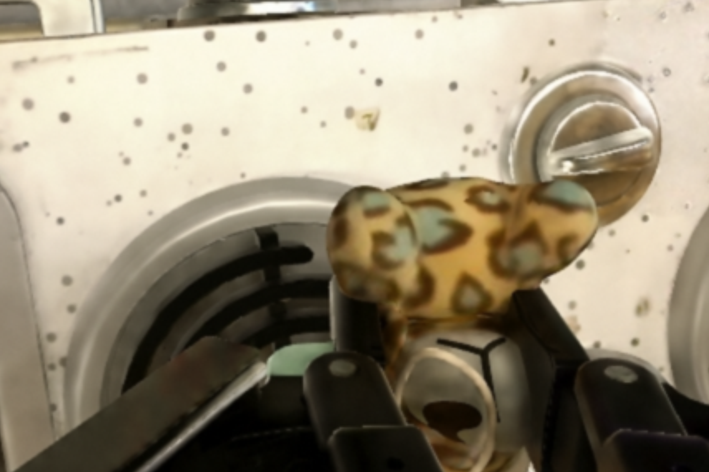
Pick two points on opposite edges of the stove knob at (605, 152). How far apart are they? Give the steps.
Physical size ≈ 3.5 cm
Edges: (545, 124), (642, 169)
Apparent size = √((642 − 545)² + (169 − 124)²) = 107 px
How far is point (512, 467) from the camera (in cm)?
17.0
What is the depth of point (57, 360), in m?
0.251
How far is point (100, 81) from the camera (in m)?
0.236
